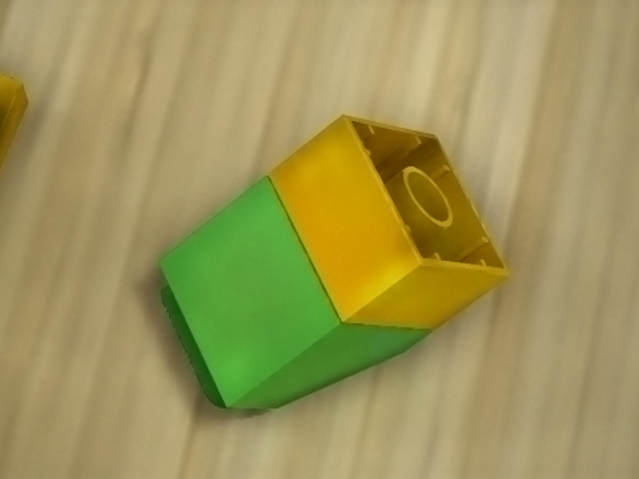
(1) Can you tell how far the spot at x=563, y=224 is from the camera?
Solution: ~17 inches
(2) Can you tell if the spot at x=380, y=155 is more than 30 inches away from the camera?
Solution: no
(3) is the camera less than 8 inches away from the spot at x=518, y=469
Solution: no
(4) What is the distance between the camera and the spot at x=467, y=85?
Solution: ~17 inches
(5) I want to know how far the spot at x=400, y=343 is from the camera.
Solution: ~16 inches
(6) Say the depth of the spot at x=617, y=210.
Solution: ~17 inches
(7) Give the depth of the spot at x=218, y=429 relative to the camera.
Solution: ~16 inches
